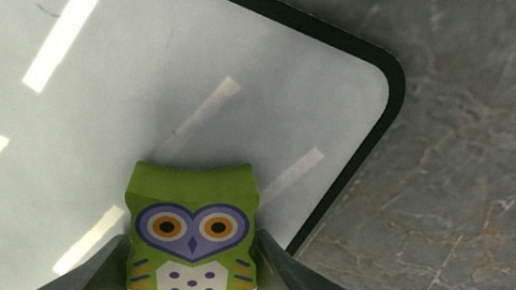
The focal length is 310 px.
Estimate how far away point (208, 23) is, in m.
0.10
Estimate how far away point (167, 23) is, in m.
0.10
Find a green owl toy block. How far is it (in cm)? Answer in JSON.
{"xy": [207, 208], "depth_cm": 11.3}
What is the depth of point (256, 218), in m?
0.15
